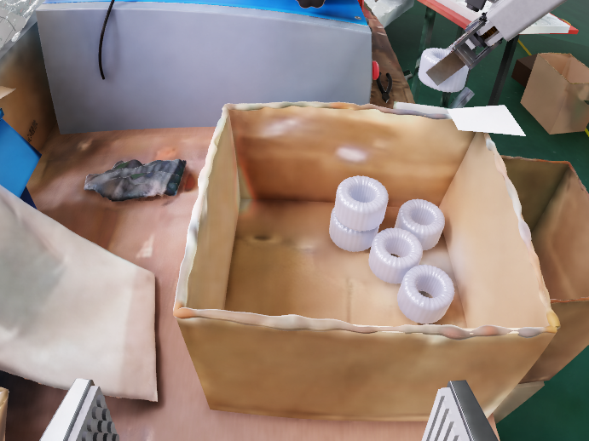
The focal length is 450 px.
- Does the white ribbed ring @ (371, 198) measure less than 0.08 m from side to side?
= Yes
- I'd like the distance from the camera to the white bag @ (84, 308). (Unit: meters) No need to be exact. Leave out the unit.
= 0.45
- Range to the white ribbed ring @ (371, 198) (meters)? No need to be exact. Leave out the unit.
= 0.56
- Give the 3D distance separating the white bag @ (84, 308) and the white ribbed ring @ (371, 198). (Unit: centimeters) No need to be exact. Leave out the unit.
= 37
